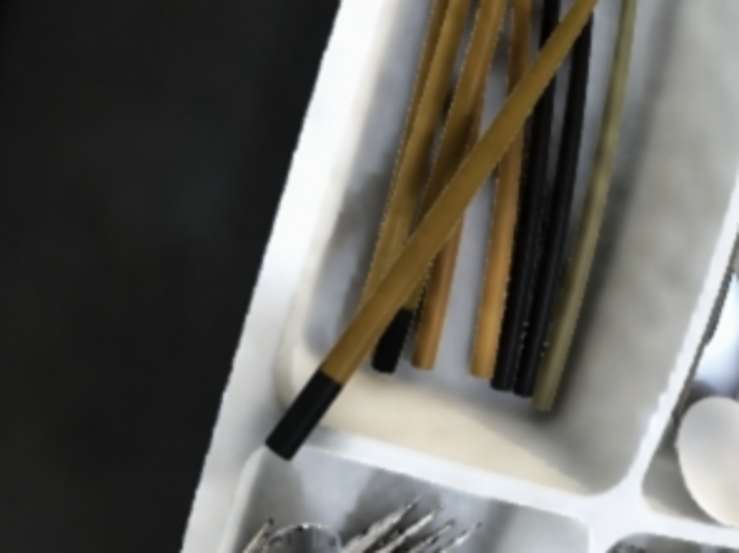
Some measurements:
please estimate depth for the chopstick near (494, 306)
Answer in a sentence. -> The chopstick near (494, 306) appears at a camera distance of 16.4 centimeters.
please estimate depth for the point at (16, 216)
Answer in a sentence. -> The point at (16, 216) appears at a camera distance of 15.9 centimeters.
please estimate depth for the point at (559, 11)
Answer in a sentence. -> The point at (559, 11) appears at a camera distance of 15.8 centimeters.
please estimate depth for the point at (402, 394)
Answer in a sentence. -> The point at (402, 394) appears at a camera distance of 16.1 centimeters.
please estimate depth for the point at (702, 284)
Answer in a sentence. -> The point at (702, 284) appears at a camera distance of 13.3 centimeters.
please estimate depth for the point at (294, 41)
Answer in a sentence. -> The point at (294, 41) appears at a camera distance of 16.0 centimeters.
